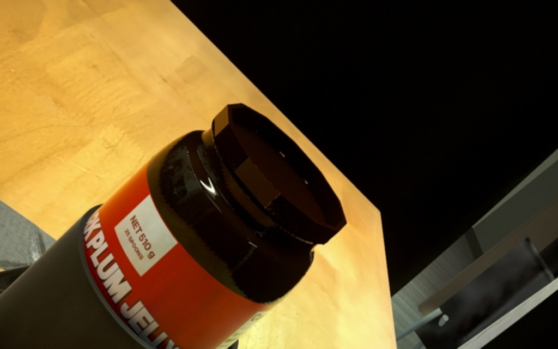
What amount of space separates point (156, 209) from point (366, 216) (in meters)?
0.62

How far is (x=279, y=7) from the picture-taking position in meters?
0.90

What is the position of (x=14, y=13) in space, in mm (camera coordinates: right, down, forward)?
(-185, -113, 510)

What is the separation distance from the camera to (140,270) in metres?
0.24

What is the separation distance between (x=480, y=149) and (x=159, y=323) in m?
0.79

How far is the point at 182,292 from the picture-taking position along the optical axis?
0.24m

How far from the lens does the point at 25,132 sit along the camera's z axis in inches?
16.24

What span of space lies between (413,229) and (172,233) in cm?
81.6

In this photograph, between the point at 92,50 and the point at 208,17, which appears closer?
the point at 92,50

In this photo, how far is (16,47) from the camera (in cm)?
47.6

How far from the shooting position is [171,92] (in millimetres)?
640

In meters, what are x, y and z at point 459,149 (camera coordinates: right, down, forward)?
(0.238, -0.033, 0.963)

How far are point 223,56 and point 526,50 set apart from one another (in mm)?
378

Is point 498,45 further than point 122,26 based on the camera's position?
Yes

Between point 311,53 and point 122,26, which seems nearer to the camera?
point 122,26

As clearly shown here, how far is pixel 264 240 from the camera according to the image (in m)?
0.24

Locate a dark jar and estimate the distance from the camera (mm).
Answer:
(172, 265), 237 mm

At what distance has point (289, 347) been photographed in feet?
1.55
